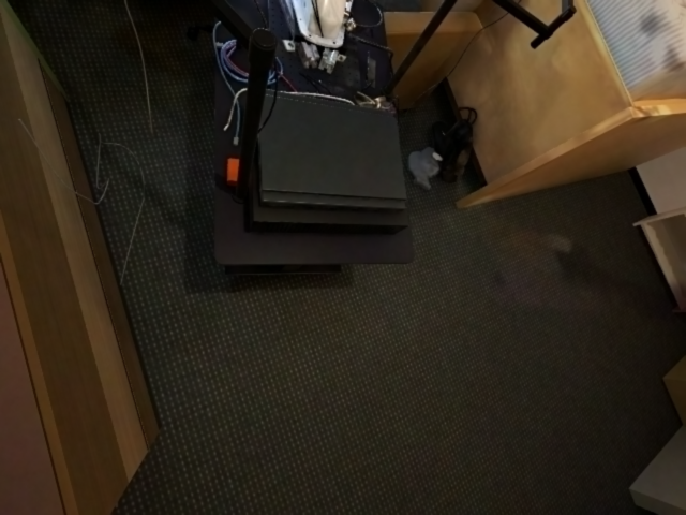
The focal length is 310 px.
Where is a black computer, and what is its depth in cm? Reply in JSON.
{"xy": [296, 157], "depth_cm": 77.3}
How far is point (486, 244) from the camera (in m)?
2.063
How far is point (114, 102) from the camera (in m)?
1.449
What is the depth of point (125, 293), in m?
1.302
